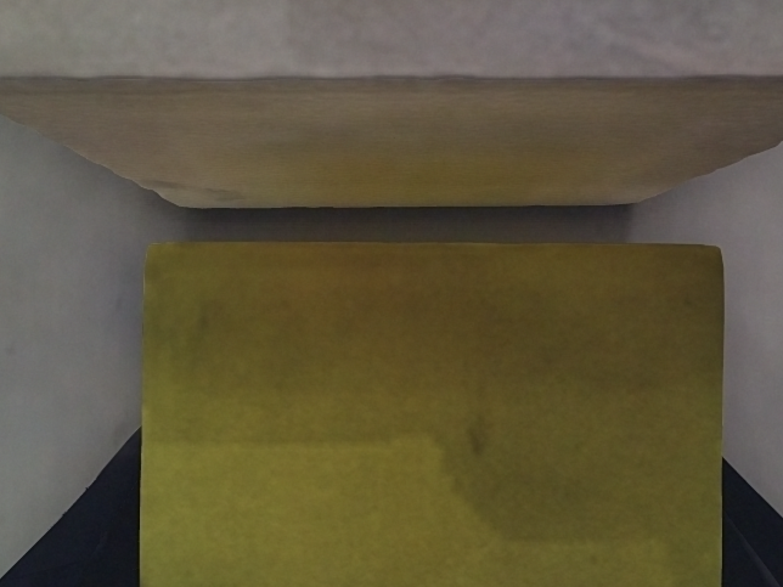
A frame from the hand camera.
Question: I need to center on the point at x=120, y=229. Shift left or right? Tell me briefly.
Answer: Left.

Question: What's the left-right, up-down, front-back correction to get the jaws on the point at x=685, y=227? Reply in plain English.
Answer: Roughly 4.8 cm to the right, 1.8 cm up and 4.3 cm forward.

Question: Quick check: fingertips to the point at x=120, y=229, along the approach axis, how far? Tell me briefly.
Answer: 4.3 cm more.

Question: Please tell me how far I should go up or down in the tool frame to center on the point at x=120, y=229. Tell me briefly.
Answer: Target offset 1.8 cm up.

